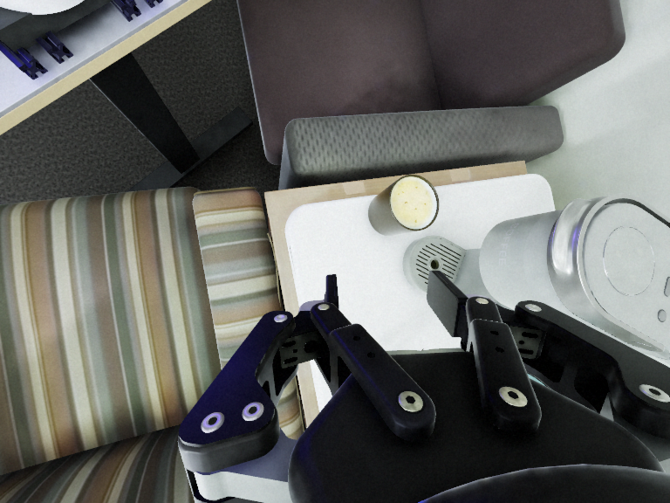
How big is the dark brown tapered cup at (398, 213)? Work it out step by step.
Real size ~ 12.0 cm
Endpoints: (376, 230), (434, 187)
Size in pixels = sqrt((434 - 376)**2 + (230 - 187)**2) = 72 px
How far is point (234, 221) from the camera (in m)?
0.500
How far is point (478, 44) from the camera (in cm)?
69.9
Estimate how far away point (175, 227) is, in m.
0.658
